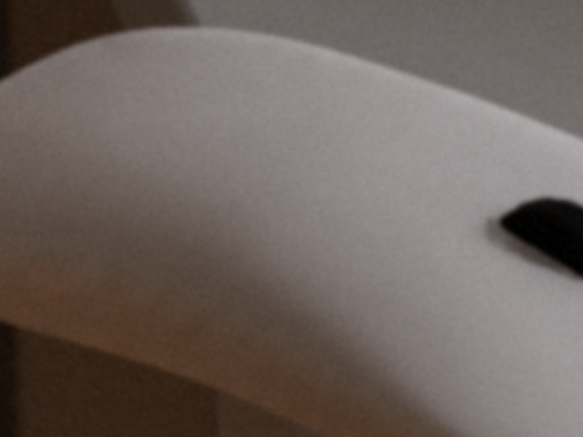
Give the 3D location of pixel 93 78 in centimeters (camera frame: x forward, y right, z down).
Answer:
(56.5, -2.2, -1.6)

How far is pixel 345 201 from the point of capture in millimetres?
537

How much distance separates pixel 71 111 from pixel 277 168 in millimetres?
28

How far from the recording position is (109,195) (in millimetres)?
543

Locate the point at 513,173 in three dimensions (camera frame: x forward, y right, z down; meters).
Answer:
(0.545, 0.024, -0.005)

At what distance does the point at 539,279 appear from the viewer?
530 millimetres

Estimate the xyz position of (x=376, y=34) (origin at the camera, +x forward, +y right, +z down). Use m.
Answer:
(0.622, 0.010, -0.022)

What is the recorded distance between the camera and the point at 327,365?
0.523m

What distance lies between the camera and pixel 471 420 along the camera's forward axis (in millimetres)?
516

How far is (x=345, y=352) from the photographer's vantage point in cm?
52.3

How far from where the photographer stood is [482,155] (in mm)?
547

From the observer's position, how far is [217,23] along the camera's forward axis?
624 mm

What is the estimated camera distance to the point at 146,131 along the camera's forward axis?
21.65 inches
